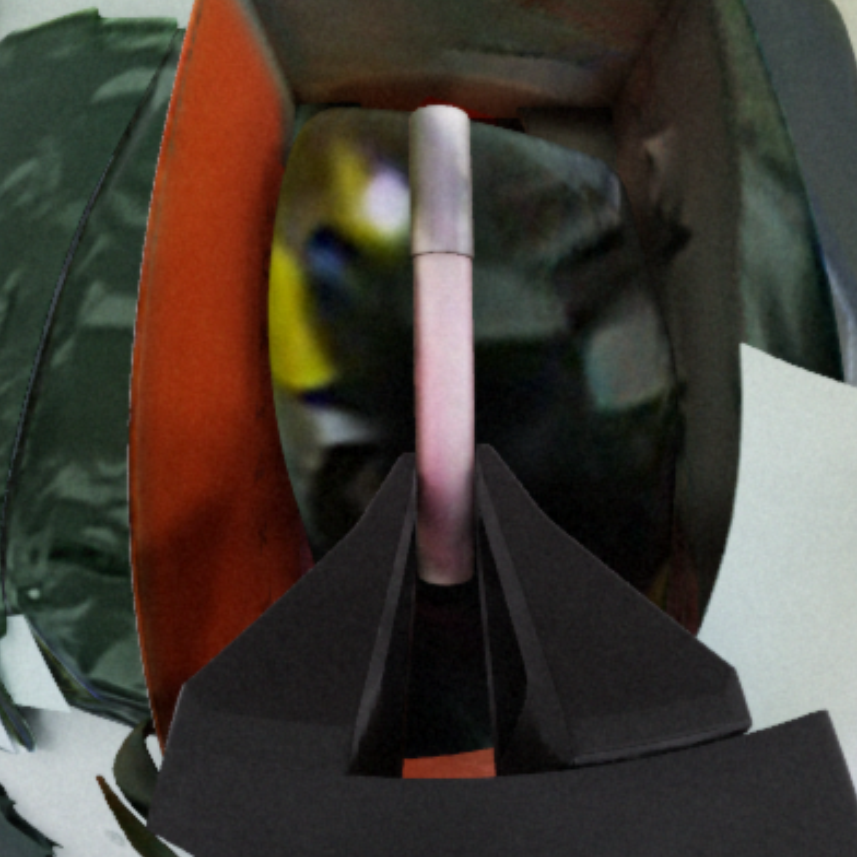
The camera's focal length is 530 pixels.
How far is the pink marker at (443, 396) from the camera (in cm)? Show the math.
Real span ≈ 6.7 cm
Edges: (441, 253), (447, 585)
Apparent span = √((447 − 441)² + (585 − 253)²) = 332 px
Depth = focal length × real span ÷ apparent span = 530 × 6.7 ÷ 332 = 10.7 cm
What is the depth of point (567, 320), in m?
0.139
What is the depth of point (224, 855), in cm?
3.0
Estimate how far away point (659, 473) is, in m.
0.149
